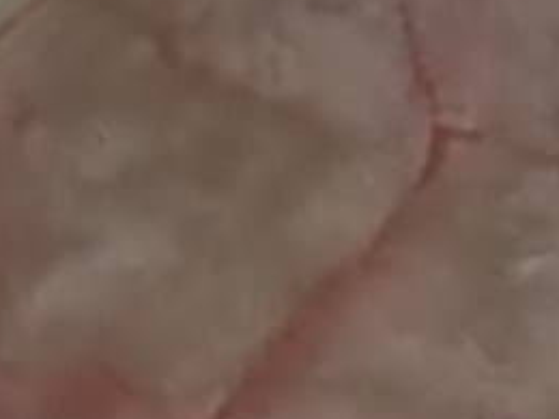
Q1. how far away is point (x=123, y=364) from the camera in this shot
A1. Around 0.445 m.

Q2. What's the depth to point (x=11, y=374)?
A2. Around 0.450 m.

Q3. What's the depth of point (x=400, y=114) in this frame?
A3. Around 0.483 m.

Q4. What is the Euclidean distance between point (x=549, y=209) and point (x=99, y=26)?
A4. Around 0.192 m.

